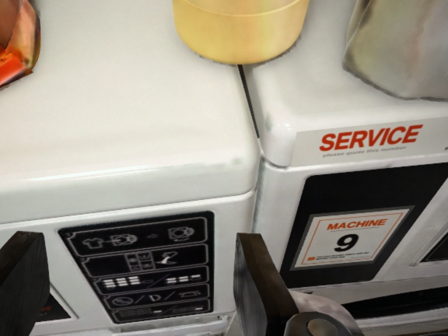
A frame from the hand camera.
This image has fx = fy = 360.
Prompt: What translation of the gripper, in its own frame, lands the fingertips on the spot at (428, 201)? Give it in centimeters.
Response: You'd move 20.9 centimeters to the right, 5.1 centimeters down and 17.0 centimeters forward.

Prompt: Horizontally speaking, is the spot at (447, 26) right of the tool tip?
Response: Yes.

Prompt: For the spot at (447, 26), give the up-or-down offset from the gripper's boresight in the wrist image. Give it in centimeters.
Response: Approximately 7.3 centimeters up.

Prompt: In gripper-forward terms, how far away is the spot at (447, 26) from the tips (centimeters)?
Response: Looks like 9.1 centimeters.

